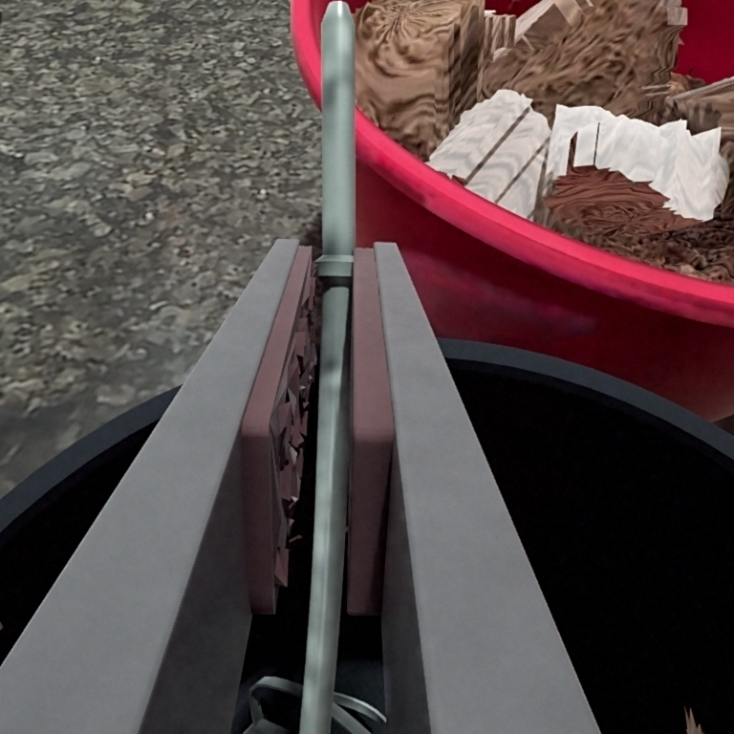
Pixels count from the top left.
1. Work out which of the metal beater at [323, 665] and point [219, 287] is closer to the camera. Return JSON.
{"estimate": "metal beater at [323, 665]"}
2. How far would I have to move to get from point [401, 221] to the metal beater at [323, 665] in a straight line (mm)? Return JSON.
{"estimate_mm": 152}
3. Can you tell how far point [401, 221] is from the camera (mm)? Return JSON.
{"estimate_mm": 213}
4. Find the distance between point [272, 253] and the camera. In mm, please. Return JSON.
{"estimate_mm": 86}
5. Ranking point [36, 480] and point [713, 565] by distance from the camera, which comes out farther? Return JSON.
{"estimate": "point [713, 565]"}
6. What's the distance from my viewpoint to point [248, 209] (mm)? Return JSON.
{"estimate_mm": 389}
